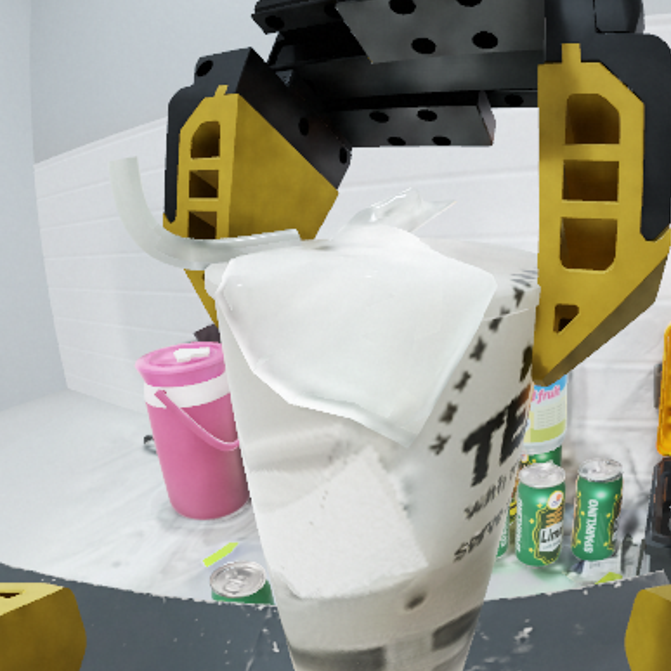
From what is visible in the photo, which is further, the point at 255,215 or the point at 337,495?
the point at 255,215

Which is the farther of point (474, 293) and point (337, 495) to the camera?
point (337, 495)

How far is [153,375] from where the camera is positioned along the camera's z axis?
0.705 m

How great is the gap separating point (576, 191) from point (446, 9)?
0.051 m

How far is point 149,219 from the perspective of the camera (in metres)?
0.115

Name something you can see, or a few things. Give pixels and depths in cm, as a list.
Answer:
- white drink cup (344, 455): 9.9 cm

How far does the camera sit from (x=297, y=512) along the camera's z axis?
4.36 inches

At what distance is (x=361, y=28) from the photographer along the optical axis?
0.386ft

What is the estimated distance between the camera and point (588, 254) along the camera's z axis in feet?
0.346

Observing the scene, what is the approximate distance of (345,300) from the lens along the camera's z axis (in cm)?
8.1

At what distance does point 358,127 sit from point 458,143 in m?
0.033

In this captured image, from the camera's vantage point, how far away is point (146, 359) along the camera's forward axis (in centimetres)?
76.2

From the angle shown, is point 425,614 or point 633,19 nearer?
point 633,19

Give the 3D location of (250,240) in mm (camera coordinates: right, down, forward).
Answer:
(-20, -22, 123)

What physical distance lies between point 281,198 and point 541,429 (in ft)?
1.780

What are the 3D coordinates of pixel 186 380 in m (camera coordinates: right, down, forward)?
(-0.200, 0.063, 0.710)

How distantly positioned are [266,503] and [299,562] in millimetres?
16

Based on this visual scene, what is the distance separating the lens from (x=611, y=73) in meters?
0.082
